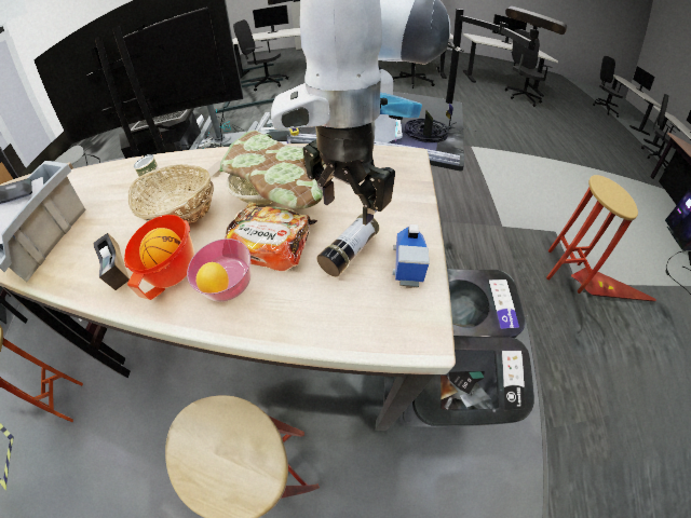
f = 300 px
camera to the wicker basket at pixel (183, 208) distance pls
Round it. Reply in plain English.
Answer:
The distance from the camera to the wicker basket at pixel (183, 208) is 0.56 metres.
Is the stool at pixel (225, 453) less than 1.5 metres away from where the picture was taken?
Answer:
yes
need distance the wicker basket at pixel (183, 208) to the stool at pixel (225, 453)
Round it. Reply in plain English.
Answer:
The distance of the wicker basket at pixel (183, 208) from the stool at pixel (225, 453) is about 0.58 metres.
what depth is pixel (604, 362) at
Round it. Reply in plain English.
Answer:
From the viewpoint of this photo, pixel (604, 362) is 1.26 metres away.
